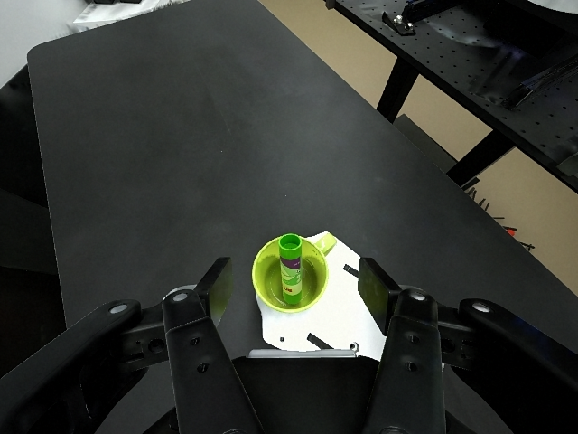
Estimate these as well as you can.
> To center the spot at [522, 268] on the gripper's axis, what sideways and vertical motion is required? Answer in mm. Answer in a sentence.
The sideways and vertical offset from the gripper's axis to the spot at [522, 268] is 375 mm to the right and 101 mm down.
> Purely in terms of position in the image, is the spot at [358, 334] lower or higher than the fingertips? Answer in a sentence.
In the image, the spot at [358, 334] appears lower than the fingertips.
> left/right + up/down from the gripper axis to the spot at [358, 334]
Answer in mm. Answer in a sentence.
You'd move 92 mm to the right and 166 mm down.
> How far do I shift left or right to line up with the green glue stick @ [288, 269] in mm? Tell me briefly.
About 4 mm to the left, I think.
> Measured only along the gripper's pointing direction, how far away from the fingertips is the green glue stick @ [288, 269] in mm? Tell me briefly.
Close to 109 mm.
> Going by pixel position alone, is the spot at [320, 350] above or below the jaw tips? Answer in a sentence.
The spot at [320, 350] appears below the jaw tips in the camera image.
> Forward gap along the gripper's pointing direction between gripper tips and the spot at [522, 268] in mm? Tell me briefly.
Roughly 200 mm.
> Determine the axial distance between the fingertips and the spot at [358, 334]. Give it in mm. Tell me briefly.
132 mm or so.
